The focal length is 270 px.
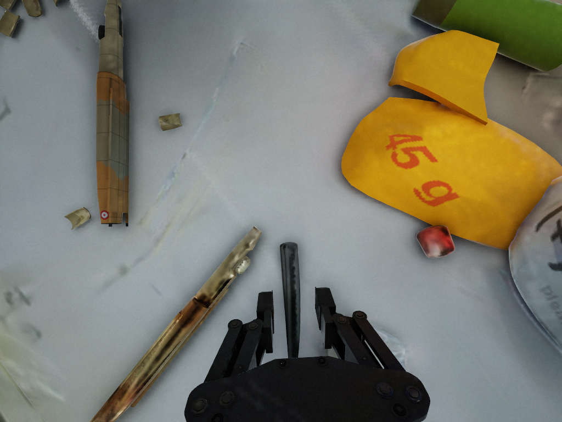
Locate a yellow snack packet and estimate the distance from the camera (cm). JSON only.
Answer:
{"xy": [425, 159], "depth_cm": 17.7}

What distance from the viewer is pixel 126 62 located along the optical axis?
0.207 m

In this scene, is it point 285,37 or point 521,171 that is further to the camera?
point 285,37

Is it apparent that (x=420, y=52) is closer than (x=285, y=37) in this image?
Yes

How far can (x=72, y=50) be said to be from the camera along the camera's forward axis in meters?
0.208

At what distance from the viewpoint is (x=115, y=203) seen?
18.5 centimetres

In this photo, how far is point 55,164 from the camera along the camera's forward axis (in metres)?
0.203

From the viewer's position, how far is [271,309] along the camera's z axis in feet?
0.499

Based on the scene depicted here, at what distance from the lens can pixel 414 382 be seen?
105 millimetres

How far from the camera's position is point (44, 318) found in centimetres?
19.6

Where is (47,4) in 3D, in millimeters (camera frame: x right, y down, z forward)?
(-180, -159, 210)

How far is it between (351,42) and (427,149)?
0.104 m

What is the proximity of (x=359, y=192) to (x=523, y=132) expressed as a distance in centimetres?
13.1

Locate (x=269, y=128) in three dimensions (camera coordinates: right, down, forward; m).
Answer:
(-0.009, -0.062, 0.204)

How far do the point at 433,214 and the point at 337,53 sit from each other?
13.9 centimetres

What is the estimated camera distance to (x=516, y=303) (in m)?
0.196

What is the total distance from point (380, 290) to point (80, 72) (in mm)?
277

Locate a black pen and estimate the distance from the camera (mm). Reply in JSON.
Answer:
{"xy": [293, 318], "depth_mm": 193}
